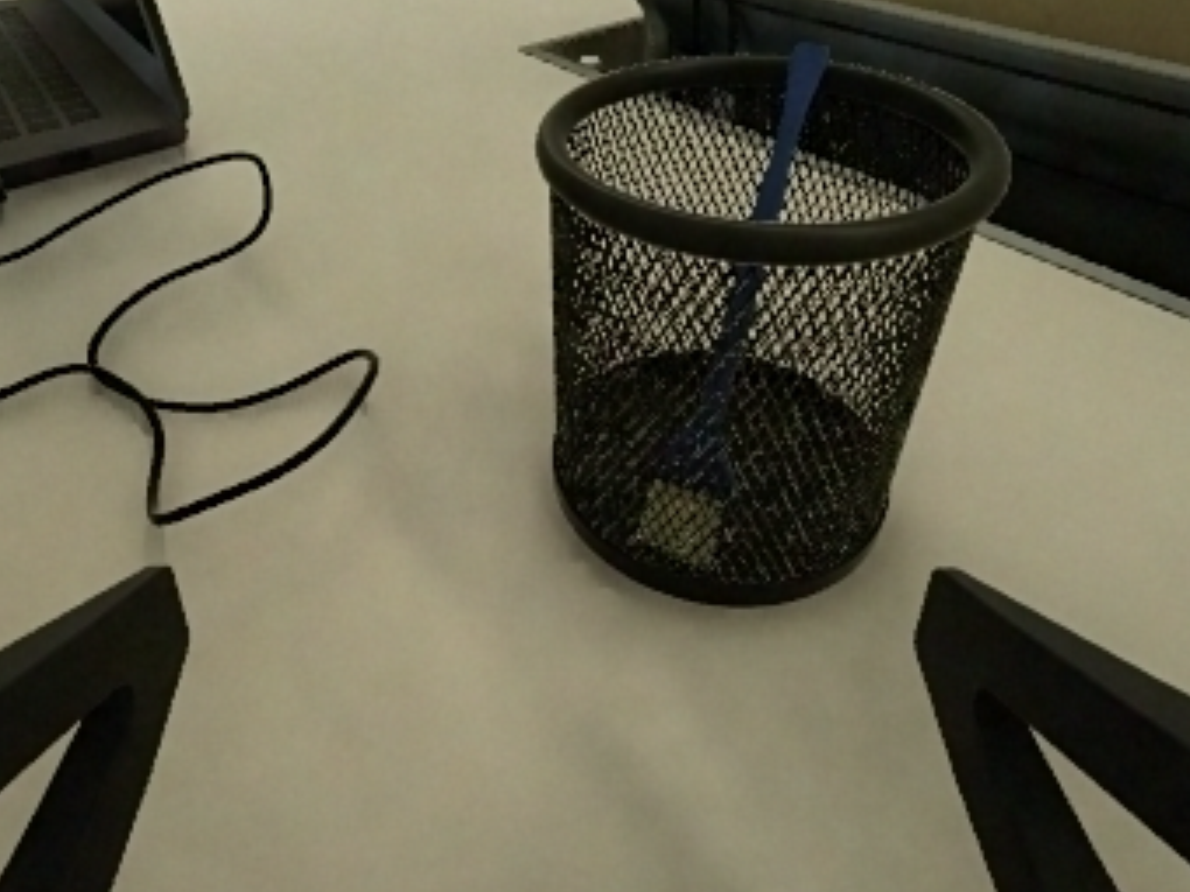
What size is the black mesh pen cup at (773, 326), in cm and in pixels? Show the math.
True span: about 12.5 cm
Opposite edges: (773, 55), (773, 605)
Span in the image = 605 - 55 = 550 px
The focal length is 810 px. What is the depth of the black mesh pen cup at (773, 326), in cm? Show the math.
Distance = focal length * true span / span in the image = 810 * 12.5 / 550 = 18.4 cm
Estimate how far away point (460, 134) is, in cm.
40.6
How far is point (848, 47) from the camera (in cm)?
39.5
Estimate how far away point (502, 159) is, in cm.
38.0
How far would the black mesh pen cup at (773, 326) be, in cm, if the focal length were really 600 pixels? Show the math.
Distance = focal length * true span / span in the image = 600 * 12.5 / 550 = 13.6 cm
